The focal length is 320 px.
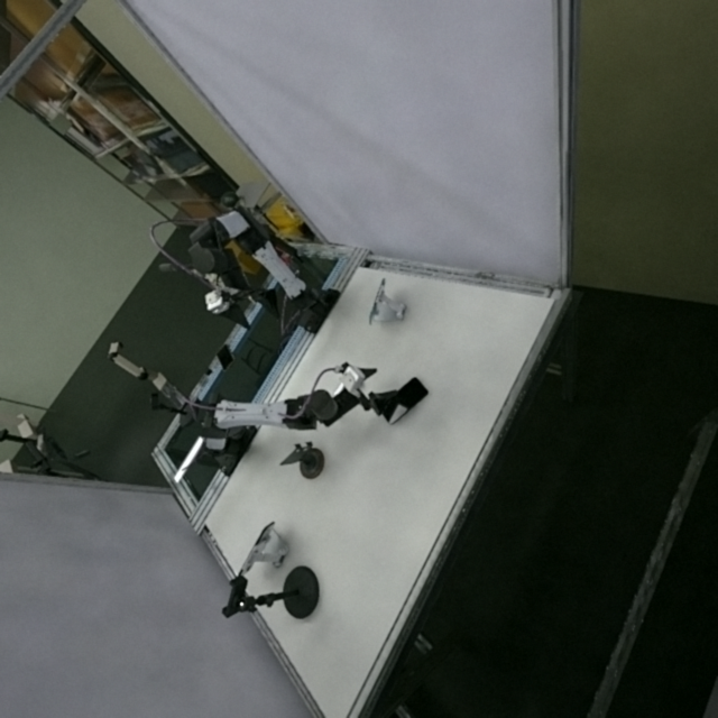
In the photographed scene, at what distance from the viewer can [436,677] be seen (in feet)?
4.454

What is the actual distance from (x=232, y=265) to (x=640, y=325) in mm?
1790

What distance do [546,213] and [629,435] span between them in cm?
119.5

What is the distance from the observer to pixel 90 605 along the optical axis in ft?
2.309

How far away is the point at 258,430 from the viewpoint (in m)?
1.203

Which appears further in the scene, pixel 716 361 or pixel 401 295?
pixel 716 361

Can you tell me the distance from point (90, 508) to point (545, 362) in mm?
1401

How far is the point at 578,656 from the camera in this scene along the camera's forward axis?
3.860 ft

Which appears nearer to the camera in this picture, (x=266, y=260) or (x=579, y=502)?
(x=266, y=260)

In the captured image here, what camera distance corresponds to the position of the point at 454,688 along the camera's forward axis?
1314 mm

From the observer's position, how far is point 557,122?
1.660ft

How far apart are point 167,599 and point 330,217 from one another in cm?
129.4

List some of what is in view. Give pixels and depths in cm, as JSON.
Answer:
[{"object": "black phone stand", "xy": [295, 594], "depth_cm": 81.8}]

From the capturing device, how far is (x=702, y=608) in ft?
3.537

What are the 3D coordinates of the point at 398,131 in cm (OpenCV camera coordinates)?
(8.9, -50.6, 71.0)

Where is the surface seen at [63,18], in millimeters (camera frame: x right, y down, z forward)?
(-679, -782, 732)

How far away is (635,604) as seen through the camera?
99.6cm

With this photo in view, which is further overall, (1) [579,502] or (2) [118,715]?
(1) [579,502]
